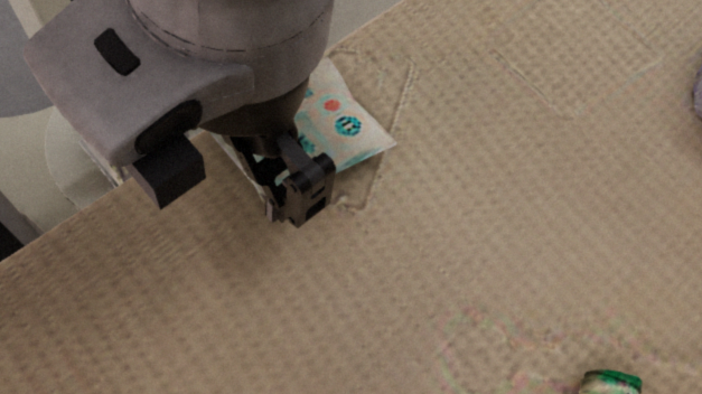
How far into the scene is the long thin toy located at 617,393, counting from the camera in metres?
0.452
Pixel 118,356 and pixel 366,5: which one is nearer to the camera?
pixel 118,356
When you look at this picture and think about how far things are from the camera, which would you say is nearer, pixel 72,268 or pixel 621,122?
pixel 72,268
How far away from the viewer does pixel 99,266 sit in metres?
0.490
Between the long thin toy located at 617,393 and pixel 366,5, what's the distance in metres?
1.073
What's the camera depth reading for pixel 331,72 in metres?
0.532
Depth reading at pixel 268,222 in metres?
0.512
